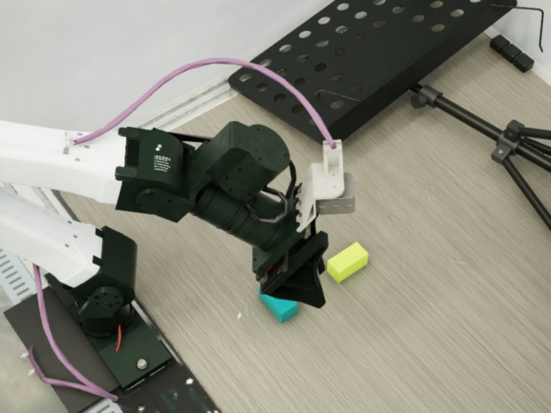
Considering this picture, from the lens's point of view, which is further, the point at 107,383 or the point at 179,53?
the point at 179,53

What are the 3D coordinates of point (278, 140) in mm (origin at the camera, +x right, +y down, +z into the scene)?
(3, -68, 1005)

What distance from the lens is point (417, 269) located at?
1303 mm

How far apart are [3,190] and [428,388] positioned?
1.833 feet

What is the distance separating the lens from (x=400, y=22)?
150.0 cm

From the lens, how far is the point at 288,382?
120.7 cm

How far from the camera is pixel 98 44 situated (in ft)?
4.506

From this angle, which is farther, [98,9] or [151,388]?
[98,9]

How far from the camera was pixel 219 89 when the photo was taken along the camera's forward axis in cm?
152.1

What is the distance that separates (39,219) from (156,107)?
1.663 ft

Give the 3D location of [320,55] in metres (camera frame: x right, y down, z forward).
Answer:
(0.069, -0.232, 1.497)

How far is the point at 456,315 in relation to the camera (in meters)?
1.260

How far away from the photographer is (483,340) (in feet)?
4.059

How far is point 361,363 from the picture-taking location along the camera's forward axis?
122.1 centimetres

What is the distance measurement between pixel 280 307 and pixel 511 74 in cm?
56.1

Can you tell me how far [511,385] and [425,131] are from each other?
1.373 feet

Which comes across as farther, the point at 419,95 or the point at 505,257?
the point at 419,95
